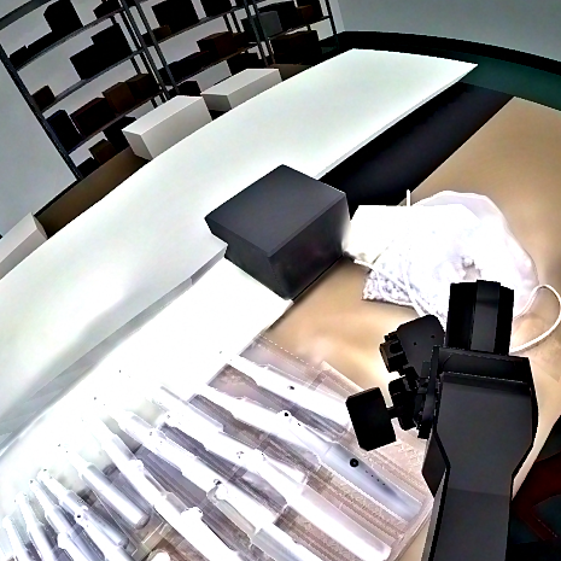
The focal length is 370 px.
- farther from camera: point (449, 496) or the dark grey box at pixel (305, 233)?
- The dark grey box at pixel (305, 233)
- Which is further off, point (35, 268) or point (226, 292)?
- Point (35, 268)
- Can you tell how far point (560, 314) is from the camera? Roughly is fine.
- 44 centimeters
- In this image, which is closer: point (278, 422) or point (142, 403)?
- Point (278, 422)
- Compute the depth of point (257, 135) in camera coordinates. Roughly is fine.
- 88 centimeters
